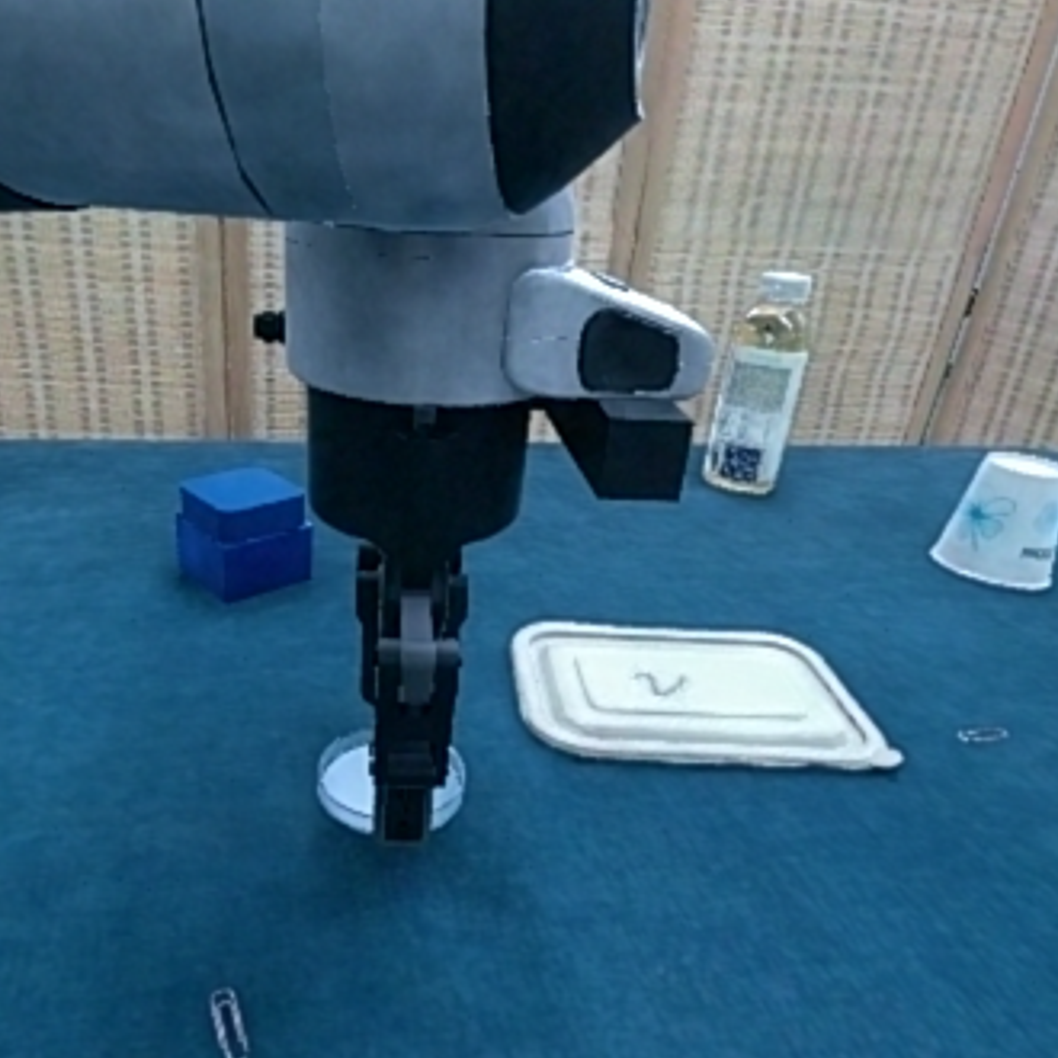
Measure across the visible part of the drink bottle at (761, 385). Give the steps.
Real span ~ 16.1 cm
Edge pixels: (738, 490), (782, 298)
Span in pixels = sqrt((782 - 738)**2 + (490 - 298)**2) = 197 px
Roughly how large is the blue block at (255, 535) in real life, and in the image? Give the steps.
Real span ~ 8.5 cm
Edge pixels: (176, 535), (310, 535)
Span in pixels = 310 - 176 = 134 px
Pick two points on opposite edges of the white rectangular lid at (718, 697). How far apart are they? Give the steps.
Real span ~ 18.3 cm
Edge pixels: (516, 687), (855, 704)
Span in pixels = sqrt((855 - 516)**2 + (704 - 687)**2) = 339 px
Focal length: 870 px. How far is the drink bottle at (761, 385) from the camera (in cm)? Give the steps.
Distance = focal length * real span / span in pixels = 870 * 16.1 / 197 = 71.1 cm
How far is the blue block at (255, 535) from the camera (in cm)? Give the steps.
Distance = focal length * real span / span in pixels = 870 * 8.5 / 134 = 55.2 cm
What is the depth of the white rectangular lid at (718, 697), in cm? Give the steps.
Distance = focal length * real span / span in pixels = 870 * 18.3 / 339 = 47.0 cm
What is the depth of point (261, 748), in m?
0.409
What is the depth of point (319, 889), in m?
0.335
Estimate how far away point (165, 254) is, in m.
0.973
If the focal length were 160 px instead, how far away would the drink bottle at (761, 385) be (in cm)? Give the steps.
Distance = focal length * real span / span in pixels = 160 * 16.1 / 197 = 13.1 cm
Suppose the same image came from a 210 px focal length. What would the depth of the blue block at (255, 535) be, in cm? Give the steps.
Distance = focal length * real span / span in pixels = 210 * 8.5 / 134 = 13.3 cm
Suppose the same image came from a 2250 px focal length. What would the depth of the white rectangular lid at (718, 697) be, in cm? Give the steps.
Distance = focal length * real span / span in pixels = 2250 * 18.3 / 339 = 121.5 cm
